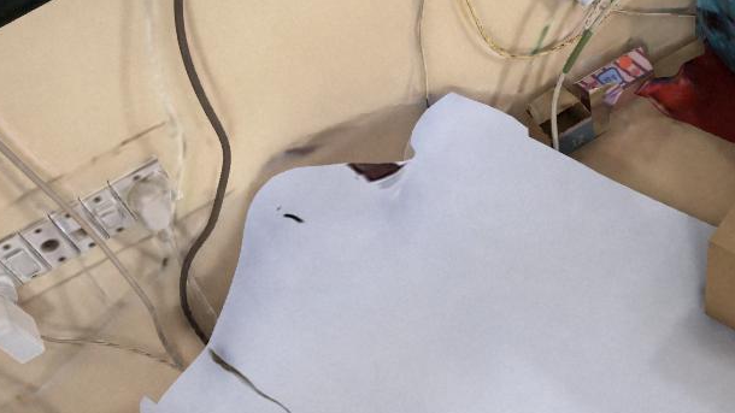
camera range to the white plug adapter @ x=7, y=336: 34.5 inches
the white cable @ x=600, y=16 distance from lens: 37.3 inches
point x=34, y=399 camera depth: 41.4 inches
